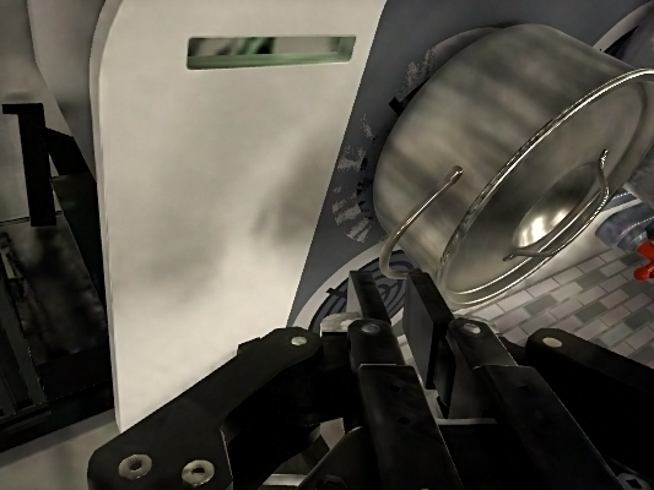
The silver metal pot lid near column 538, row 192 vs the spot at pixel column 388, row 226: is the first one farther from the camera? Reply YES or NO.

NO

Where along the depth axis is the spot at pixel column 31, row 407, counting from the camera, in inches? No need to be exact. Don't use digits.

ten inches

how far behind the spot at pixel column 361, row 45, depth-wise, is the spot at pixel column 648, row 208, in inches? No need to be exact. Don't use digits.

thirteen inches

